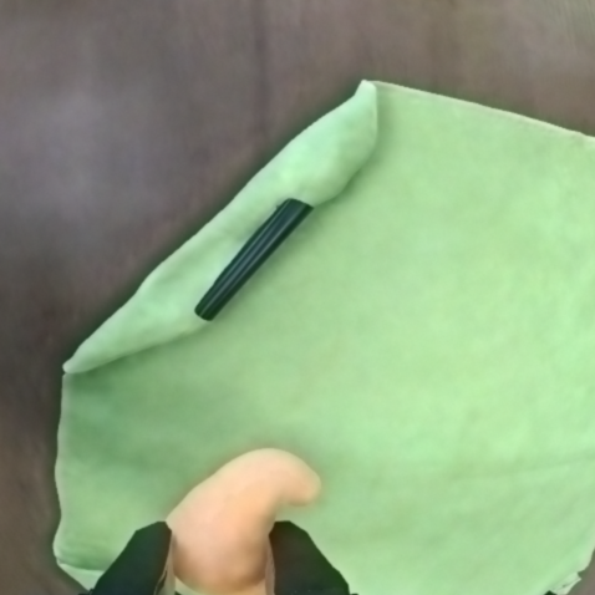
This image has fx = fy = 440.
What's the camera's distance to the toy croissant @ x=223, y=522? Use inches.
4.5 in
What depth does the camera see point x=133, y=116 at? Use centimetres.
13.1 cm
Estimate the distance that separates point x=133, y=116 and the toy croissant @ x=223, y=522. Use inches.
5.1 in
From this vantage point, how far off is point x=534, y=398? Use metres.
0.175 m
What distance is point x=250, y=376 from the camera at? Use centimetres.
15.0 cm
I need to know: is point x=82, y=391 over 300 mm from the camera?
no
